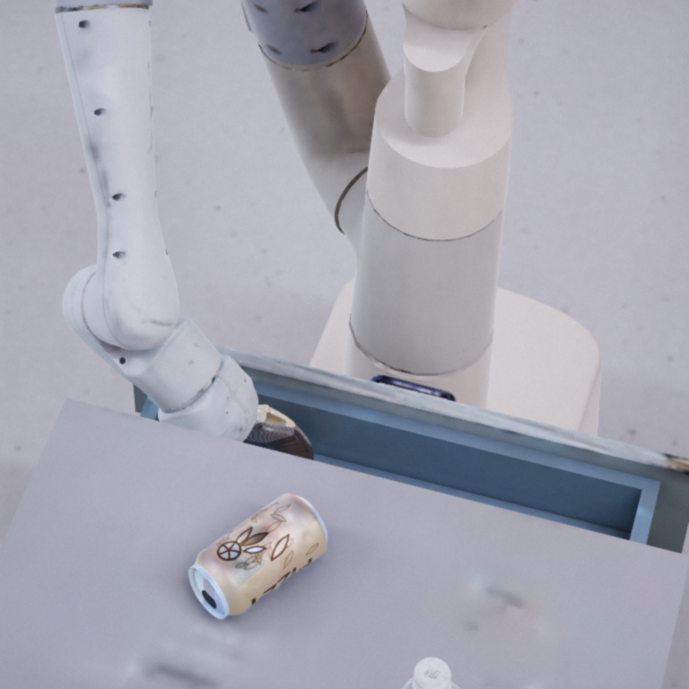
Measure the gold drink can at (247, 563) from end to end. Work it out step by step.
Physical span ≈ 12.9 cm
Edges: (198, 599), (318, 512)
Span in the image = √((318 − 198)² + (599 − 512)²) = 148 px
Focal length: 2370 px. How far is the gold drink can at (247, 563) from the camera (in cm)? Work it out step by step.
Depth = focal length × physical span ÷ span in the image = 2370 × 12.9 ÷ 148 = 206.6 cm
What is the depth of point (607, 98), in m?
3.661
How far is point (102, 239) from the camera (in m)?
2.205
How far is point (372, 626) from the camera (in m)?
2.064
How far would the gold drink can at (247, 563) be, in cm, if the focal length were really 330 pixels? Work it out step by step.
Depth = focal length × physical span ÷ span in the image = 330 × 12.9 ÷ 148 = 28.8 cm
